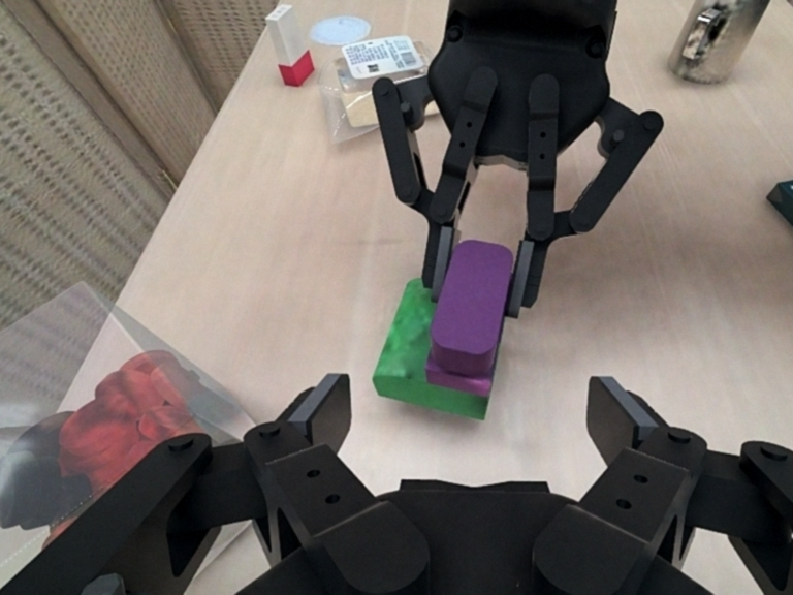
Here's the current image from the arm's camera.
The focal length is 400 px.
gripper has to go right for the small rectangular block at (296, 72)? No.
If the end effector travels 18 centimetres straight along where it's pointed, does it stop short of the small rectangular block at (296, 72)? Yes.
where's the purple toy block at (474, 279) from the tool tip, lateral vertical and depth
Report lengths in cm. Roughly is fine. Spell it out. Zero centimetres right, four centimetres up and four centimetres forward.
